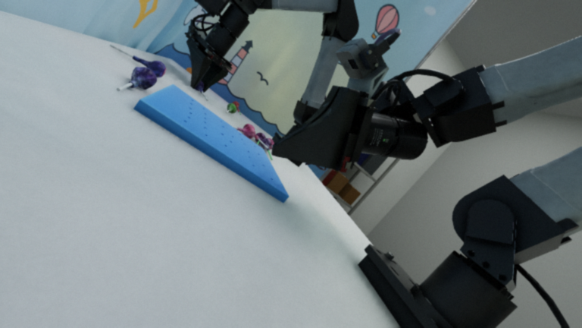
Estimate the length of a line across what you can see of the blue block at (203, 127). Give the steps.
Real size ≈ 19.3 cm
Edges: (150, 94), (277, 174)
Size in the image = √((277 - 150)² + (174 - 94)²) = 150 px
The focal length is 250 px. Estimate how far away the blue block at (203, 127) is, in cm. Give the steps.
Distance = focal length × real size / size in the image = 250 × 19.3 / 150 = 32.2 cm
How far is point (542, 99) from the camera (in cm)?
27.2
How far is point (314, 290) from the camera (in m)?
0.19
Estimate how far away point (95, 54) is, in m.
0.30
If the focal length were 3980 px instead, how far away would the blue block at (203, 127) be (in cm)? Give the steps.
Distance = focal length × real size / size in the image = 3980 × 19.3 / 150 = 512.1 cm
